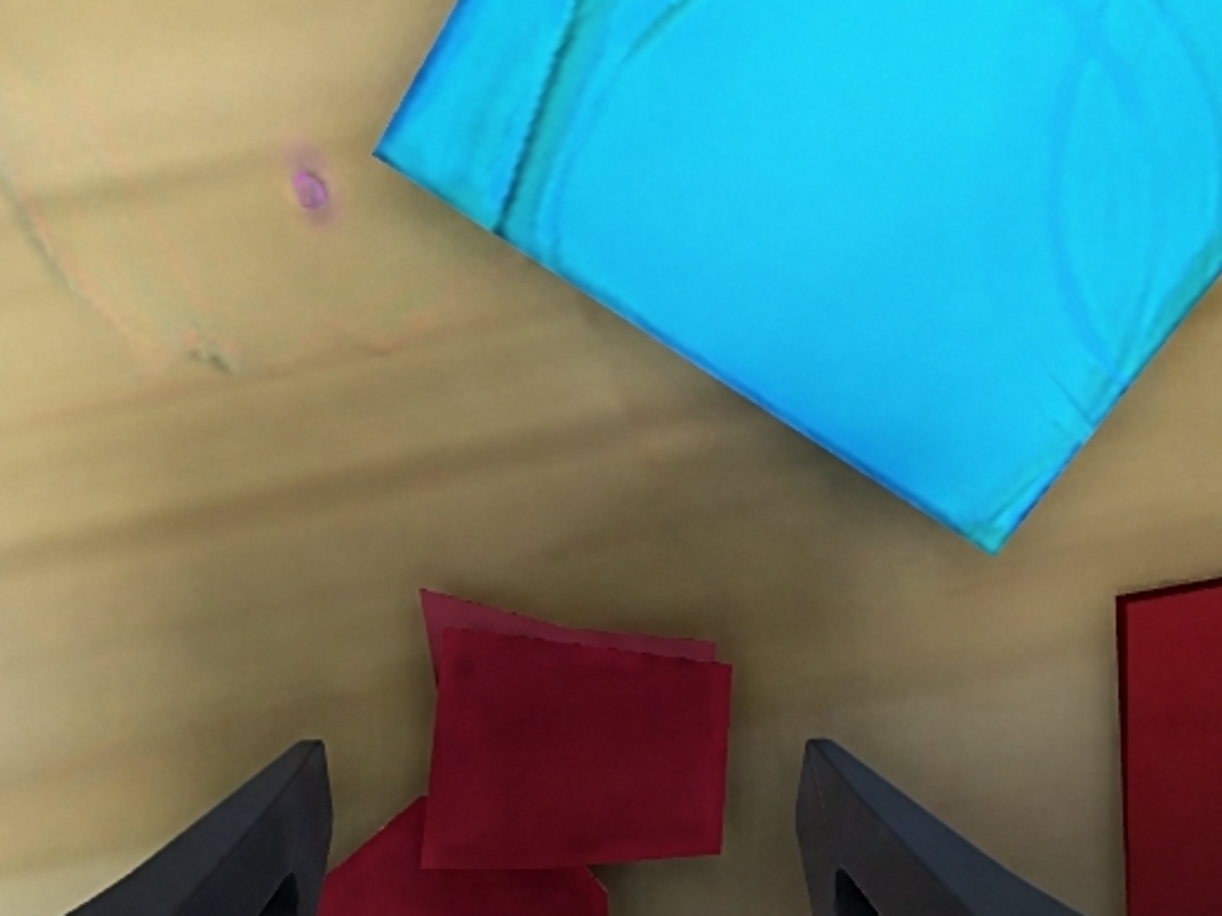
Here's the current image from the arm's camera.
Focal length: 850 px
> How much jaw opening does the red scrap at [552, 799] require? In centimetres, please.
Approx. 4.0 centimetres
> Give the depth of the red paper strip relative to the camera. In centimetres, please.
Approx. 12.2 centimetres
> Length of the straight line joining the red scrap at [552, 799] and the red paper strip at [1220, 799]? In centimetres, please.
Approx. 9.6 centimetres
